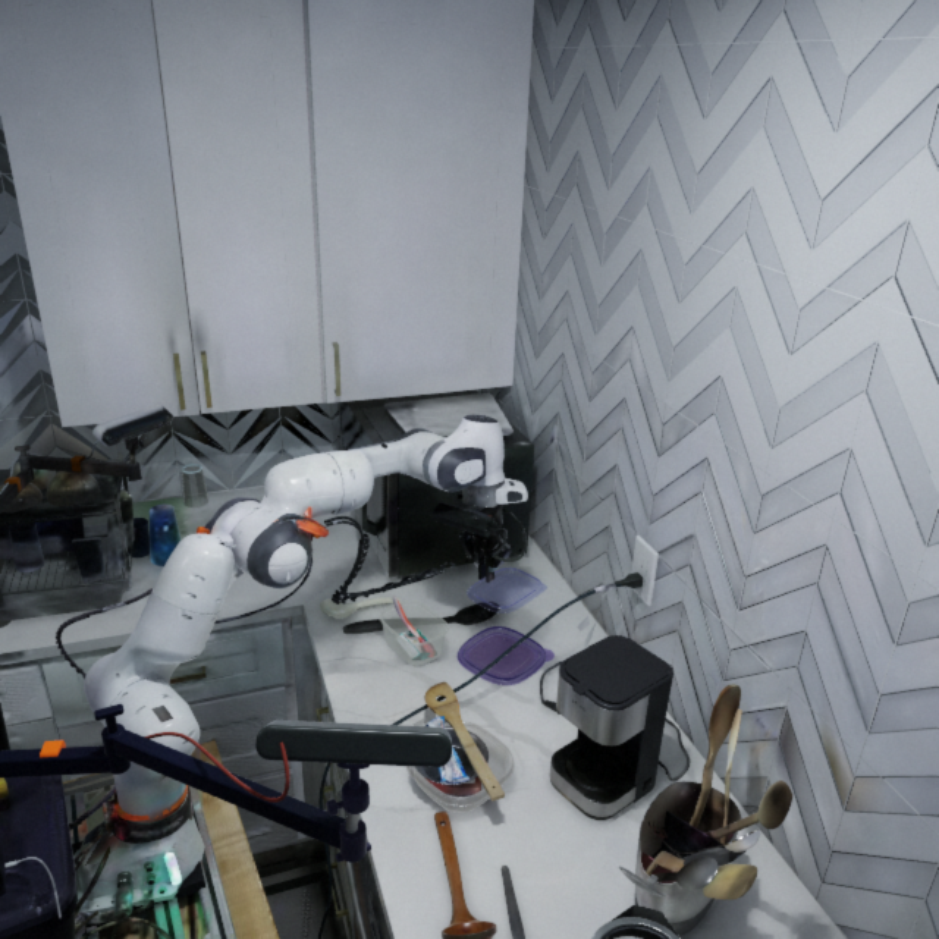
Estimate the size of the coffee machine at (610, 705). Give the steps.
Physical span ≈ 30.7 cm
Opposite edges: (592, 818), (622, 636)
Span in the image = sqrt((622 - 592)^2 + (818 - 636)^2) = 184 px
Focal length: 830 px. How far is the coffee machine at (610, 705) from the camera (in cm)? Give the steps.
Depth = focal length * physical span / span in the image = 830 * 30.7 / 184 = 138.5 cm
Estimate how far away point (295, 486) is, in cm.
135.2
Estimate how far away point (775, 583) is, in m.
1.291
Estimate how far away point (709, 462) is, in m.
1.418
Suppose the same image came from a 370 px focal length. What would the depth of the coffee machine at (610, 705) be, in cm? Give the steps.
Depth = focal length * physical span / span in the image = 370 * 30.7 / 184 = 61.7 cm
